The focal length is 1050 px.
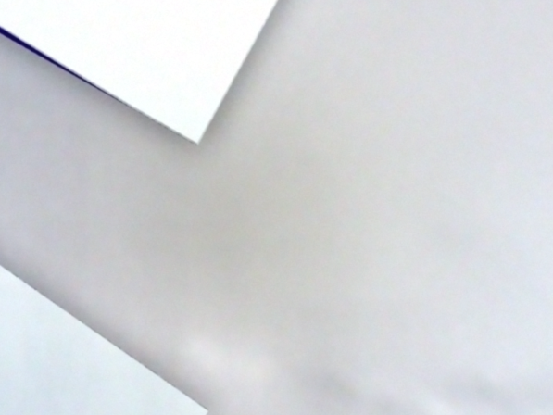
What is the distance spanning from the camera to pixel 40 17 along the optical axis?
0.192 m

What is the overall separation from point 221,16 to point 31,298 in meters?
0.063

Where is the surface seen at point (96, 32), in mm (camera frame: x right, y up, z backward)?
(-33, 32, -193)

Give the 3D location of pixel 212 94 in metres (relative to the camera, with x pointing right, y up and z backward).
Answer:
(-0.012, 0.021, -0.193)

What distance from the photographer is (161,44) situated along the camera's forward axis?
19.3 cm

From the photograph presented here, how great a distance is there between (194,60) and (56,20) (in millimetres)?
26

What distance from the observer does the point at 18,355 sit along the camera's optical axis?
194 millimetres

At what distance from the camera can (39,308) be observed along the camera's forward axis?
7.68 inches

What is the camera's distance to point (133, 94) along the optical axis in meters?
0.192

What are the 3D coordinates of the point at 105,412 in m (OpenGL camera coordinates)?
(-0.032, -0.038, -0.195)

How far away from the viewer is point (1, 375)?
0.194m

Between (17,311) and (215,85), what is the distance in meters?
0.056

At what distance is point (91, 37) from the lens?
0.193 metres

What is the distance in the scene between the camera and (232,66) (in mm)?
194

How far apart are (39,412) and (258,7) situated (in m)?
0.086

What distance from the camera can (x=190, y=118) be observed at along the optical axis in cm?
19.3
